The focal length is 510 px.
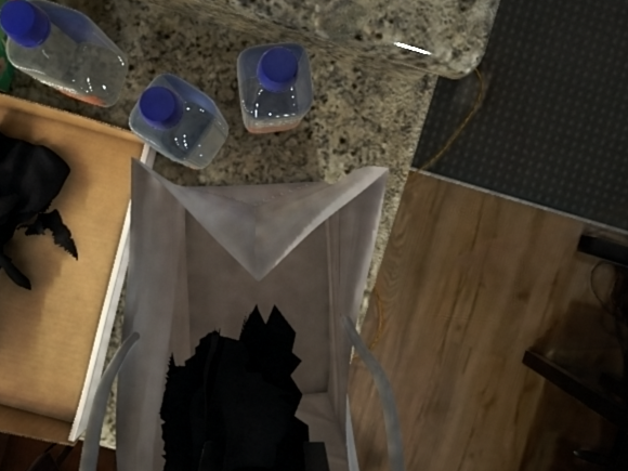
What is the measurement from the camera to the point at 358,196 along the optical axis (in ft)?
0.90

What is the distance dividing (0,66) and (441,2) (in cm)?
42.6

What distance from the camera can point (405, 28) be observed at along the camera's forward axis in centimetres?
42.8

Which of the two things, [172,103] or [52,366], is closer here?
[172,103]

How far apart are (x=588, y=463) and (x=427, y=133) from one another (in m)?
1.05

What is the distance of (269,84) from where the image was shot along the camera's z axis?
36.3 centimetres

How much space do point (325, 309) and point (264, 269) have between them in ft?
1.11

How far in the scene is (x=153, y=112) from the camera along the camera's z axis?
34.9cm

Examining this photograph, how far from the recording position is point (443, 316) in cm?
148.0

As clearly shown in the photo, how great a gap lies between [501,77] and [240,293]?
1182 millimetres

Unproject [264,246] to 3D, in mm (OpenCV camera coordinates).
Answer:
(-26, 5, 257)

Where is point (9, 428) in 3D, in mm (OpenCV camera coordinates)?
(-308, 194, 500)

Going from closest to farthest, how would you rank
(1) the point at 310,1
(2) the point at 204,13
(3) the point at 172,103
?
(3) the point at 172,103
(1) the point at 310,1
(2) the point at 204,13

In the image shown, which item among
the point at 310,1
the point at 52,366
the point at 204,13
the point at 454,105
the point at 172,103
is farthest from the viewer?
the point at 454,105

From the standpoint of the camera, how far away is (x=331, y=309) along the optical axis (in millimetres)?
488

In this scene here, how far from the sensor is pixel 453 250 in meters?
1.47

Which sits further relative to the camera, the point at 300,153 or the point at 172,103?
the point at 300,153

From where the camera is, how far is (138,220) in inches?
8.91

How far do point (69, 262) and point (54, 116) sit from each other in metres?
0.15

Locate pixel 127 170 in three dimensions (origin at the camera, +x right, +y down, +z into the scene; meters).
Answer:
(-0.200, -0.069, 0.522)

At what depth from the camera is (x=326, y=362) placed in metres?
0.56

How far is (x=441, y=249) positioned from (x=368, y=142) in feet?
3.17

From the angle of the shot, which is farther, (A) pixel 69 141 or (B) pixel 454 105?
(B) pixel 454 105
